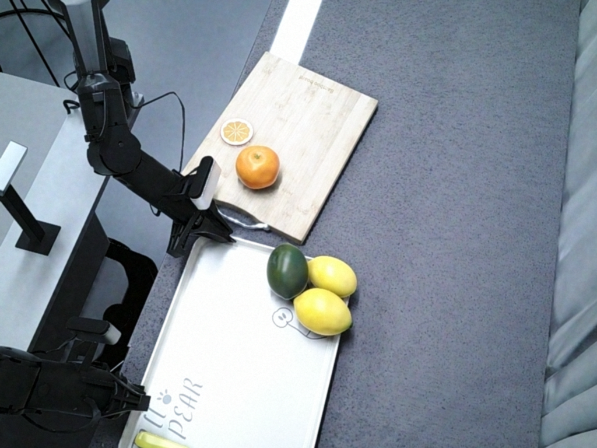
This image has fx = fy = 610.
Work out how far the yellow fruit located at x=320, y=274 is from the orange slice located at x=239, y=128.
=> approx 31.6 cm
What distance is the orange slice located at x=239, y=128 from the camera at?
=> The depth is 106.8 cm.
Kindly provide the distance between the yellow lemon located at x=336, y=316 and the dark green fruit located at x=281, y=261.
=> Best guess: 11.6 cm.
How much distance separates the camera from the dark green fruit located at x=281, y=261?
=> 91.2 cm.
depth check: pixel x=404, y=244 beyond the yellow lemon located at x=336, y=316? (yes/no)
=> yes
